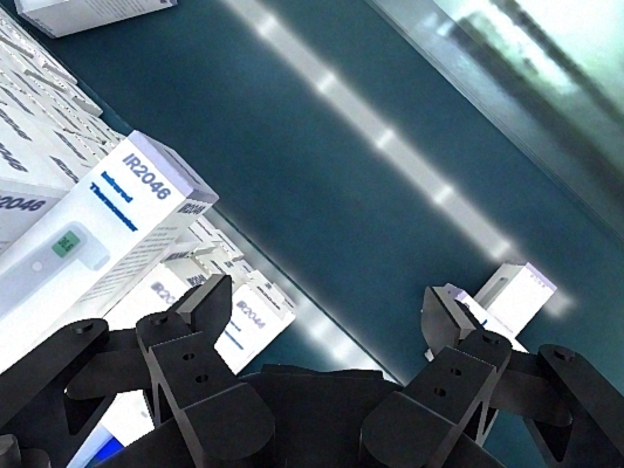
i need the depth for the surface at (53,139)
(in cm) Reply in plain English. Along the camera's viewing axis, the surface at (53,139) is 25.3cm out.
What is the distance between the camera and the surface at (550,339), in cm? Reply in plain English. Looking through the camera, the surface at (550,339) is about 41.5cm away.
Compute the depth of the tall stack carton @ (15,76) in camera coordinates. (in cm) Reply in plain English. The tall stack carton @ (15,76) sits 31.4cm from the camera.
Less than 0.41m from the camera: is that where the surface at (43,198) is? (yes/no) yes
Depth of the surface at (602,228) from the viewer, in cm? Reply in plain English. Seen from the camera, the surface at (602,228) lies at a depth of 41.2cm.
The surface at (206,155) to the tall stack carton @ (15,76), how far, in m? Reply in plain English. As the crow flies, the surface at (206,155) to the tall stack carton @ (15,76) is 0.185m.
